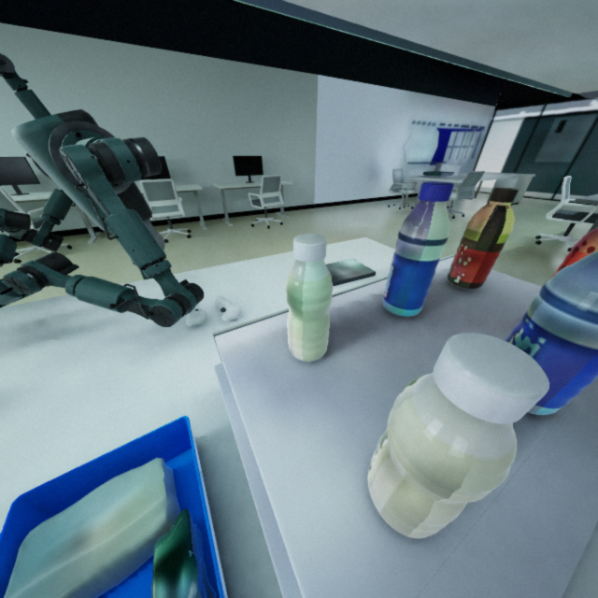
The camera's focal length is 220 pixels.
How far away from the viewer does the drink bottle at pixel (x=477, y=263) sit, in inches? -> 18.0 in
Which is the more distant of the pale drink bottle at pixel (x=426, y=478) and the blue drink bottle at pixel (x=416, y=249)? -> The blue drink bottle
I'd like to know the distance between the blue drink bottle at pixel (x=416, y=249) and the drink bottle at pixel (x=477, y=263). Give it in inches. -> 8.8 in
